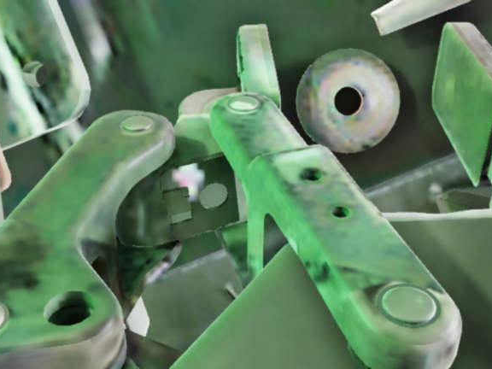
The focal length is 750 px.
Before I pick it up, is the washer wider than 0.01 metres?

yes

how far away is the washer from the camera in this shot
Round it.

around 0.18 metres

